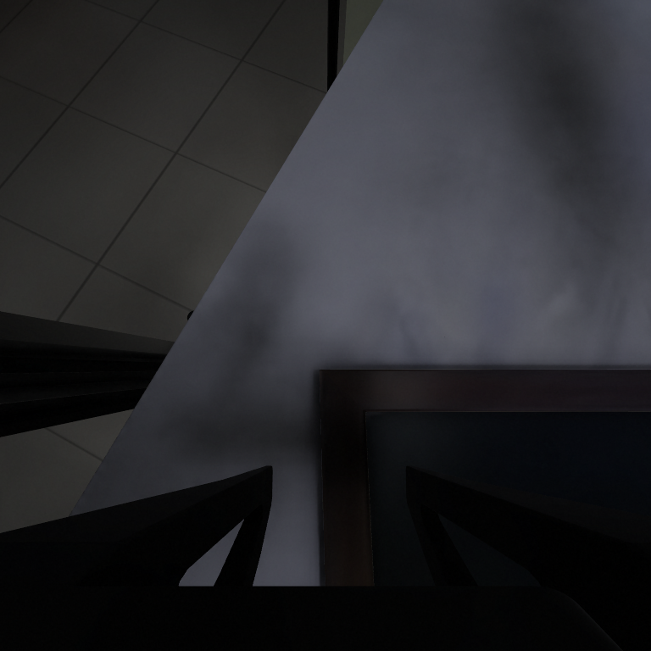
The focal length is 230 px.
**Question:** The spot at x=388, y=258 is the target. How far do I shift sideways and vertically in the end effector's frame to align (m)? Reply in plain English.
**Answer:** To center the spot at x=388, y=258 on the tool axis, the gripper moves 0.039 m to the right and 0.116 m up.

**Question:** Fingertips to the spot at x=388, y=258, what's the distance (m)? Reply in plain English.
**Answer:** From the fingertips, the distance to the spot at x=388, y=258 comes to 0.137 m.

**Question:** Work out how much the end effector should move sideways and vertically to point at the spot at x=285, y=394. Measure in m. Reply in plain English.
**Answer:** Aiming the tool tip at the spot at x=285, y=394 without moving forward requires 0.031 m to the left and 0.024 m up.

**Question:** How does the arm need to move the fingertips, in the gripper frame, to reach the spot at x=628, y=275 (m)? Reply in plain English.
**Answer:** For the jaws to reach the spot at x=628, y=275, they need to travel 0.204 m to the right, 0.103 m up and 0.059 m forward.

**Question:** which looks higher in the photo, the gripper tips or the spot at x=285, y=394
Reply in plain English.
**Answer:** The spot at x=285, y=394 is higher in the photo.

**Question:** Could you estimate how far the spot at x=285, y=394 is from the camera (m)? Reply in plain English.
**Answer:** The z-distance from the camera to the spot at x=285, y=394 is 0.147 m.

